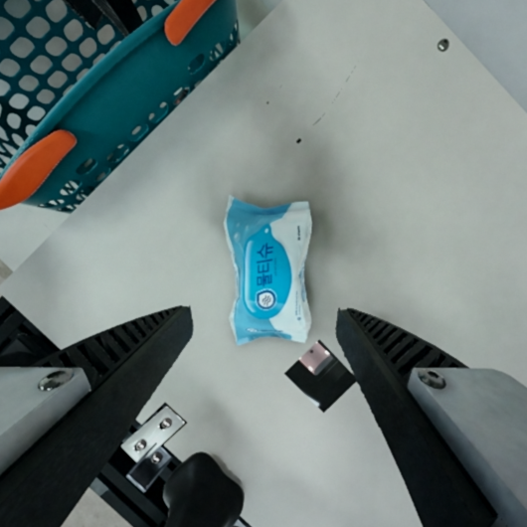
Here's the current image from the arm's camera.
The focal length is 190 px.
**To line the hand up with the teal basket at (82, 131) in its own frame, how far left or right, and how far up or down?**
6.9 inches to the left, 5.5 inches up

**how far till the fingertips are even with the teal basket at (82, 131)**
approximately 4.4 inches

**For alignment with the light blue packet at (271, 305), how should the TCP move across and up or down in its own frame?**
0.1 inches to the right, 0.4 inches down

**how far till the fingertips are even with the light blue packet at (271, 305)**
approximately 1.7 inches

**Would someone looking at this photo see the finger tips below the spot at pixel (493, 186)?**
yes

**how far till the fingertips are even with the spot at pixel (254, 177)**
approximately 5.6 inches

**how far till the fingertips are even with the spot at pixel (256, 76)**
approximately 7.1 inches

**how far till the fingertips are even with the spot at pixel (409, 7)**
approximately 8.0 inches

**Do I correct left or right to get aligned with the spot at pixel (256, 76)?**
left

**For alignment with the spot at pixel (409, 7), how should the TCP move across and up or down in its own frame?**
6.6 inches to the right, 11.8 inches up

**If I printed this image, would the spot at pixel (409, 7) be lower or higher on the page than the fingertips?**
higher

